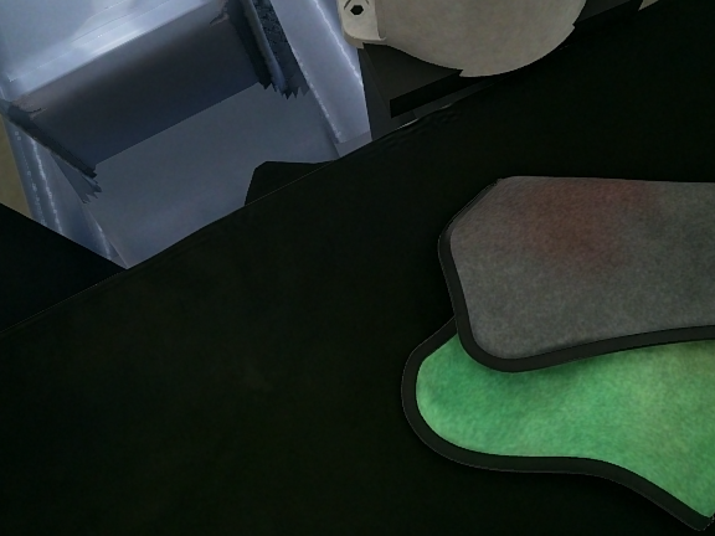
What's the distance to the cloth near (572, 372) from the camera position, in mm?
322 millimetres.
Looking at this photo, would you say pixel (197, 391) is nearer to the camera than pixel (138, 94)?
Yep.
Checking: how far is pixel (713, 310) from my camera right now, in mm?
312 millimetres.
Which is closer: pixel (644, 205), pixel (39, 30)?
Pixel (644, 205).
